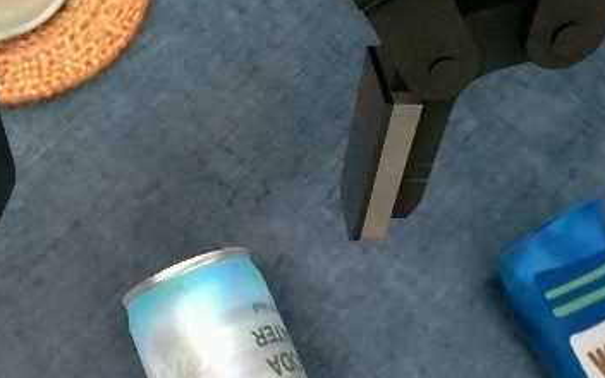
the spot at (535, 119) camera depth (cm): 33.4
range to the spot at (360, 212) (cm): 12.6
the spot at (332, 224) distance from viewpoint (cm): 28.6
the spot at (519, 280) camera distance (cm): 27.6
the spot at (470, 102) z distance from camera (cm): 32.9
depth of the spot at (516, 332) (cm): 28.7
